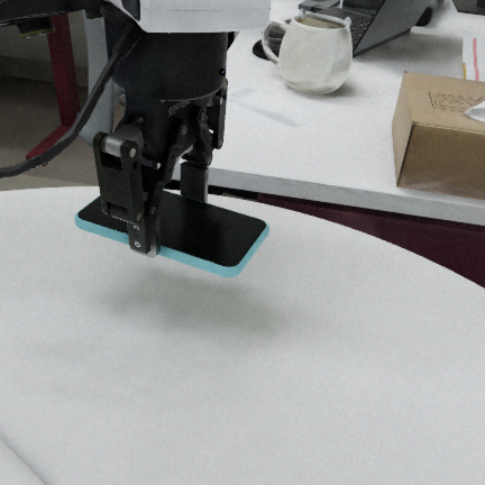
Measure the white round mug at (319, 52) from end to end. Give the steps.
Real size ≈ 15.6 cm
Opposite edges: (261, 42), (352, 59)
Apparent size = √((352 - 261)² + (59 - 42)²) = 93 px
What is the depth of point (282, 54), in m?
0.829
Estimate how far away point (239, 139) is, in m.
0.696
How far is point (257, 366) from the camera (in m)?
0.392
